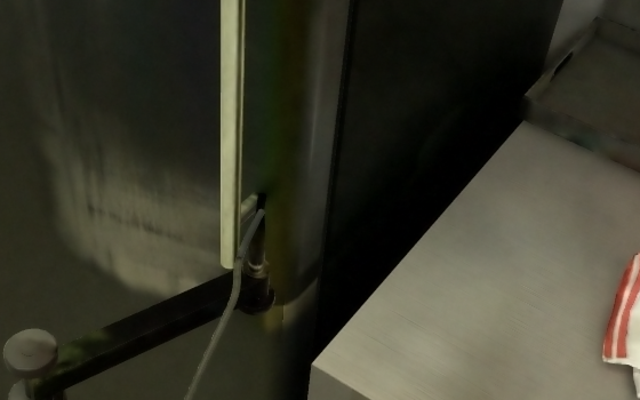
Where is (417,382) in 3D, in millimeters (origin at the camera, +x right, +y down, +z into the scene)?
(103, 192, 956)

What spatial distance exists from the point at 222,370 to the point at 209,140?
386 mm

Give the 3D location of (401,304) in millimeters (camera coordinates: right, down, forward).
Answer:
(92, 118, 1030)

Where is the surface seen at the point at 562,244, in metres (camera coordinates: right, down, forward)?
(0.295, 0.054, 1.118)

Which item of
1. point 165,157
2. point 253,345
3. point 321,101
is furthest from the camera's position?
point 253,345

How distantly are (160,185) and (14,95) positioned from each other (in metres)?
0.229

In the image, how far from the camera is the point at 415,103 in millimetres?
1093

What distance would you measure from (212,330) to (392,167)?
0.305 metres

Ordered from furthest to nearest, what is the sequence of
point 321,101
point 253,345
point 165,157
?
point 253,345
point 165,157
point 321,101

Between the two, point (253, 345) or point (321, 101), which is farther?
point (253, 345)

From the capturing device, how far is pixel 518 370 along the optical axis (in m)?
0.976

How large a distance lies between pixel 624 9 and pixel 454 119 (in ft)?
1.165

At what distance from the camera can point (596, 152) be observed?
1244mm

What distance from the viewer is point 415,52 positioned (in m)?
1.017

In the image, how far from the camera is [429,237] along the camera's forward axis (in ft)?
3.641

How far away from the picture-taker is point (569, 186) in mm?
1193

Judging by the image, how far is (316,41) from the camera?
0.804 meters

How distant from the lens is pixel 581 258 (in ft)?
3.616

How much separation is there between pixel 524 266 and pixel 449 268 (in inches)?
3.53

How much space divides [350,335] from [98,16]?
0.423m

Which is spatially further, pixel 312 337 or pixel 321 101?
pixel 312 337

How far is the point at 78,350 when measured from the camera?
0.607 meters
